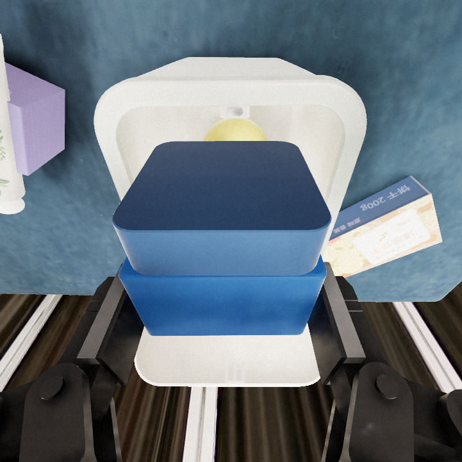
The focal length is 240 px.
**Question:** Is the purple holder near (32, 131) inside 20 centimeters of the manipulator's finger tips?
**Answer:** No.

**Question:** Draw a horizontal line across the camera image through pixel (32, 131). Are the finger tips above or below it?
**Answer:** Below.

